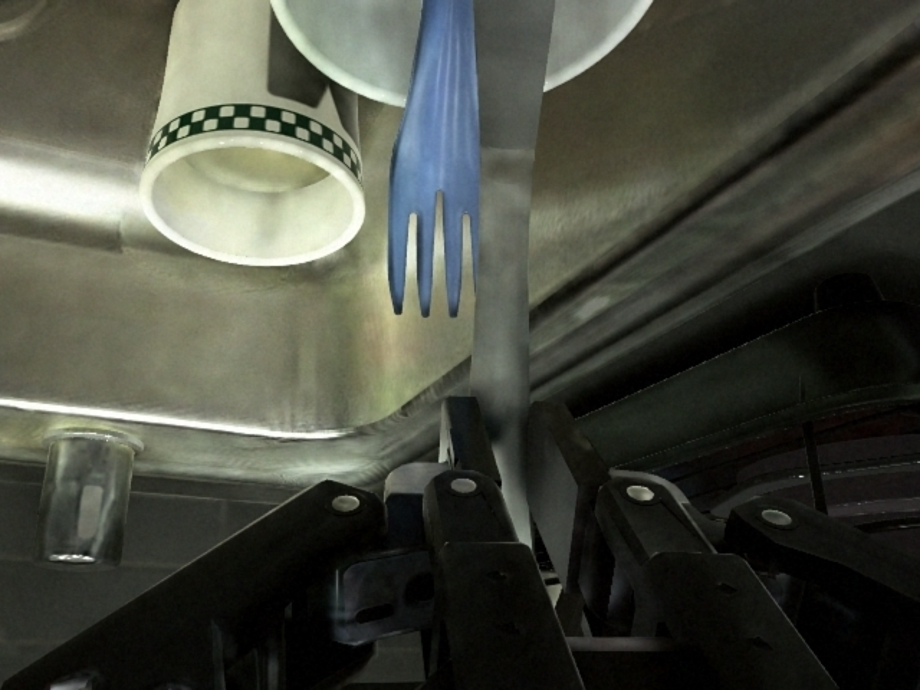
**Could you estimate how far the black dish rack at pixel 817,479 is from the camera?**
about 214 mm

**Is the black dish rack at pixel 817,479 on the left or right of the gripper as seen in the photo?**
right

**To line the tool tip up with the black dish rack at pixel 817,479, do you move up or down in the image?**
down

